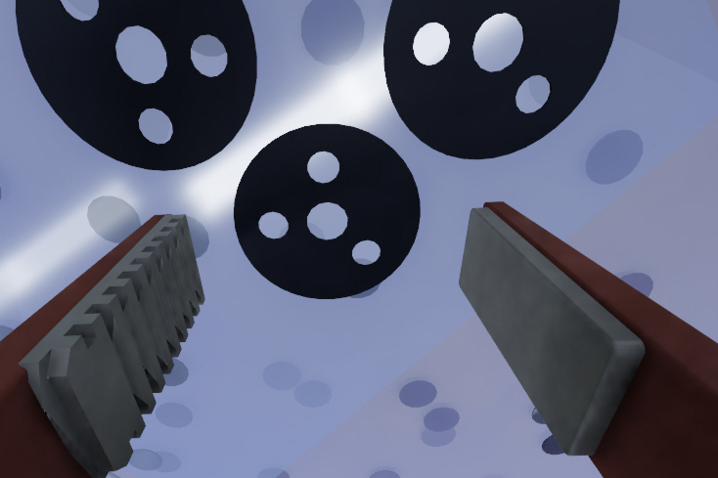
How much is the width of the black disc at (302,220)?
Approximately 4.6 centimetres
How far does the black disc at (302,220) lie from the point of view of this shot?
Approximately 9.2 centimetres
